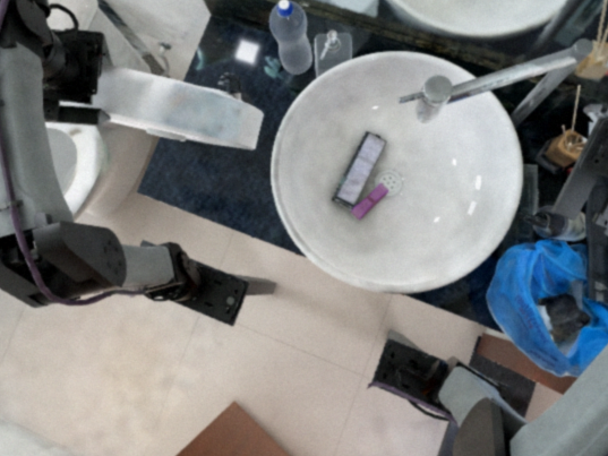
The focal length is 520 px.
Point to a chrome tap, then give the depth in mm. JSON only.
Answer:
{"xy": [562, 59], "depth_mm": 666}

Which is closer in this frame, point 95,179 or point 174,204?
point 174,204

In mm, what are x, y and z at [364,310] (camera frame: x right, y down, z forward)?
(205, 283, 1807)

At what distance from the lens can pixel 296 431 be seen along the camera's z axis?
1778mm

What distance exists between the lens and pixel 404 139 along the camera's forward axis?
3.298 feet

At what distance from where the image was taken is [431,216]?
981mm

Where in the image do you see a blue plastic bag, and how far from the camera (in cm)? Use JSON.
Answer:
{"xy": [515, 268], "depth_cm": 84.4}

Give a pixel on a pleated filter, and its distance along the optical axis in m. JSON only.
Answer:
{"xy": [370, 143], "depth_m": 0.993}

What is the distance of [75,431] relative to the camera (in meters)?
1.841

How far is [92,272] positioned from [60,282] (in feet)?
0.143

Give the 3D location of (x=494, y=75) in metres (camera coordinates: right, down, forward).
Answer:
(0.243, -0.195, 0.670)

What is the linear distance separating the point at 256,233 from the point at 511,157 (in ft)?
1.588

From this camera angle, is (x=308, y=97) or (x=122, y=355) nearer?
(x=308, y=97)

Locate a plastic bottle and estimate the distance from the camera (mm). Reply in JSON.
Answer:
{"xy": [297, 58], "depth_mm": 990}

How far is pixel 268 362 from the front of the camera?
71.38 inches

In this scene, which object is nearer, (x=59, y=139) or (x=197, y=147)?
(x=197, y=147)

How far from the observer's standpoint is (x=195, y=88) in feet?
2.428

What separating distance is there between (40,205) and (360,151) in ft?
2.127

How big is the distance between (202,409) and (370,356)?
609 mm

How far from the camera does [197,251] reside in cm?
188.2

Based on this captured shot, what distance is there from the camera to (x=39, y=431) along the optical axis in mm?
1852
